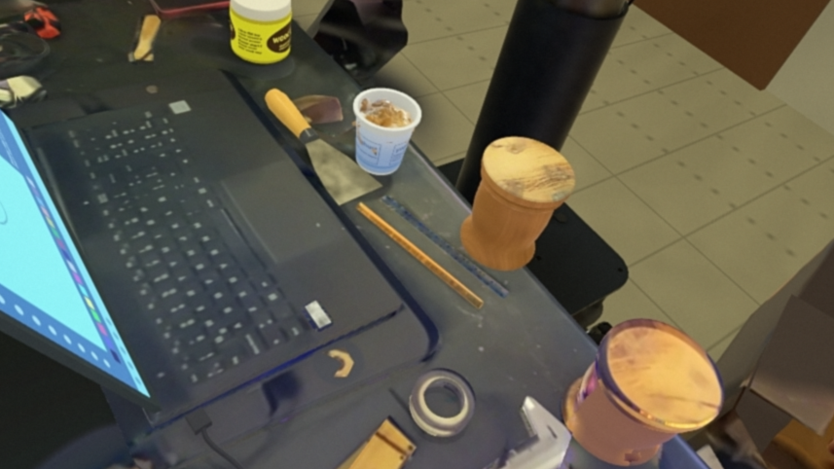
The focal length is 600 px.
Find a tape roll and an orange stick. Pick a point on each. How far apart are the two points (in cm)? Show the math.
Tape roll: pixel (422, 415), depth ≈ 48.4 cm
Orange stick: pixel (361, 206), depth ≈ 64.0 cm
Difference across the image ≈ 18.7 cm
Depth difference = 64.0 − 48.4 = 15.6 cm
Total distance = √(difference across the image² + depth difference²) = √(18.7² + 15.6²) = 24.4 cm
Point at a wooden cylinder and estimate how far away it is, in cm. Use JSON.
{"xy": [501, 195], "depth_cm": 55.2}
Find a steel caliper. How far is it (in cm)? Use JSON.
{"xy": [531, 464], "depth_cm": 48.5}
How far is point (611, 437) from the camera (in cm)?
48.0
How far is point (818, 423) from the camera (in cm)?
102.4
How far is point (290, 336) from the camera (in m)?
0.502
